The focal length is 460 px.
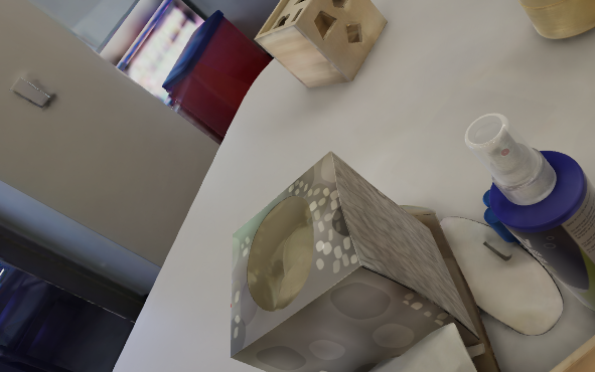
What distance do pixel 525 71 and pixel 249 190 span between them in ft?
1.586

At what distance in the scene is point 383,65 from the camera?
2.366 feet

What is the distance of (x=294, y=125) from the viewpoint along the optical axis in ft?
2.725

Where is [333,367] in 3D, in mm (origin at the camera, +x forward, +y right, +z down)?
(317, 25, 124)

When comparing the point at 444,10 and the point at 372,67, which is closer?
the point at 444,10

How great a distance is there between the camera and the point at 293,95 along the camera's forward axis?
2.984 ft

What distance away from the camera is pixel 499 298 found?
0.376 metres

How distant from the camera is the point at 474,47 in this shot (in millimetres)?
581

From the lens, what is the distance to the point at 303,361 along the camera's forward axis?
30.7 cm

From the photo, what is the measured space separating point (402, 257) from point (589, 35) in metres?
0.345

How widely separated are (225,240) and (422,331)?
51.5 centimetres

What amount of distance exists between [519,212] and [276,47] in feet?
2.052

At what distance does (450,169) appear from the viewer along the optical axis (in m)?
0.496

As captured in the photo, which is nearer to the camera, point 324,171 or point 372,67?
point 324,171

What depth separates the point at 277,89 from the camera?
0.986 m

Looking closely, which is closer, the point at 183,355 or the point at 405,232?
the point at 405,232

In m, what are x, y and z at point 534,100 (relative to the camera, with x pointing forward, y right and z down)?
(0.465, 0.244, -0.089)
